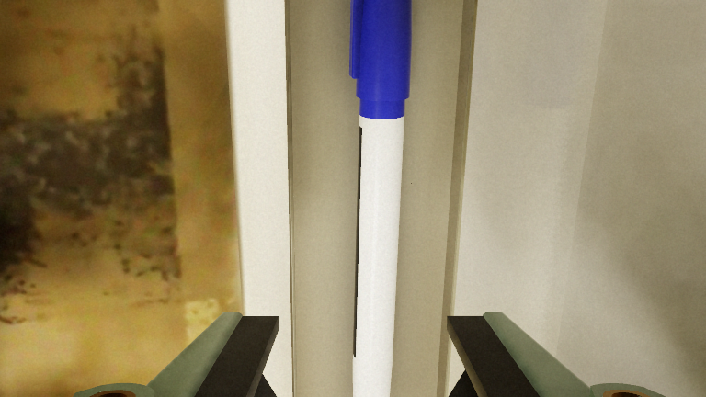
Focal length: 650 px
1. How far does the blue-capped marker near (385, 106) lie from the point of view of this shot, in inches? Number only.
6.7
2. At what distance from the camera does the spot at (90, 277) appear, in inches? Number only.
40.1
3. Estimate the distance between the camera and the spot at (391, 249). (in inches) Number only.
7.3
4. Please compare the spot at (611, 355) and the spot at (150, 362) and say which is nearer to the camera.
spot at (611, 355)
